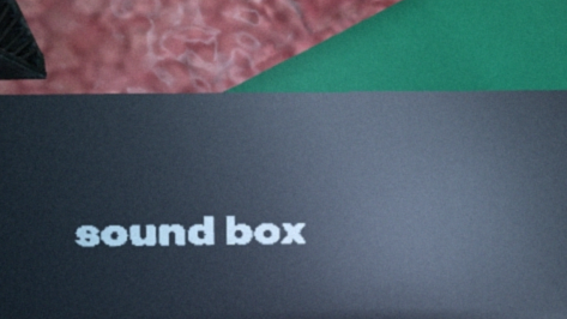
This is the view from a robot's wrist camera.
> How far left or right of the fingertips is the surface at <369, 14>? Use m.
right: 0.087 meters
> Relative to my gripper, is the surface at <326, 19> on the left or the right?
right
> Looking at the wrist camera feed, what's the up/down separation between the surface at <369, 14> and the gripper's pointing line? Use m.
up: 0.084 meters
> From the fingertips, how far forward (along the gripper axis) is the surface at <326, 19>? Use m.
around 0.067 meters
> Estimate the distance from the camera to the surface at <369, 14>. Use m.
around 0.254 meters
